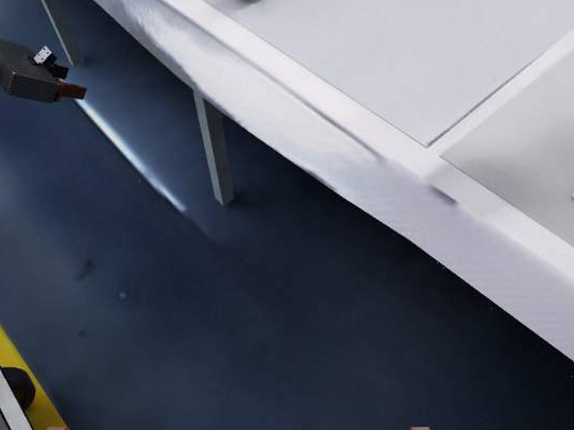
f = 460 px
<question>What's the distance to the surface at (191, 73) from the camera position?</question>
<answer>64.6cm</answer>
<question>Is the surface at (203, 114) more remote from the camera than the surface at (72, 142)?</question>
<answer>nope</answer>
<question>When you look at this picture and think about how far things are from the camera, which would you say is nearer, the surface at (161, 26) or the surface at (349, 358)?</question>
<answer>the surface at (161, 26)</answer>
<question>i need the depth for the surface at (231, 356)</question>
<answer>107.7cm</answer>
